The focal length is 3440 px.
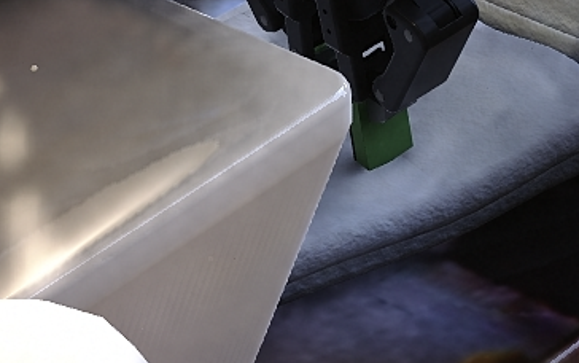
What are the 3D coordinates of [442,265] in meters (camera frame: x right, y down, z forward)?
(0.059, 0.032, 1.318)

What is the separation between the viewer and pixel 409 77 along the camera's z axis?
1253mm

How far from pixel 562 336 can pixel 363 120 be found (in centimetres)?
11.2

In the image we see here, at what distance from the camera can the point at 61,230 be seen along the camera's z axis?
1166 millimetres

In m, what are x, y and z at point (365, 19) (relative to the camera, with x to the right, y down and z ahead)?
(0.028, -0.060, 1.282)

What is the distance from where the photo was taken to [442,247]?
1.33 meters

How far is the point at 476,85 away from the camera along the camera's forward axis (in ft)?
4.46

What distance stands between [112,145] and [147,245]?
0.09 metres

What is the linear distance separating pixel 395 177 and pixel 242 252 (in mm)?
165

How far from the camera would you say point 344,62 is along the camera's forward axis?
1286 mm

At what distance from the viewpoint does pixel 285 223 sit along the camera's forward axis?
3.871 feet

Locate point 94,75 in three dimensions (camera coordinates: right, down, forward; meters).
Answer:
(-0.069, -0.037, 1.214)

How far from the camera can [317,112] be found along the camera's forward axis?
116.0 cm

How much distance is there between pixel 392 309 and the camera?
129.5 cm

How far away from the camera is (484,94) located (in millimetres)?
1355

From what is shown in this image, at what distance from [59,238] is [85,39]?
0.310 ft
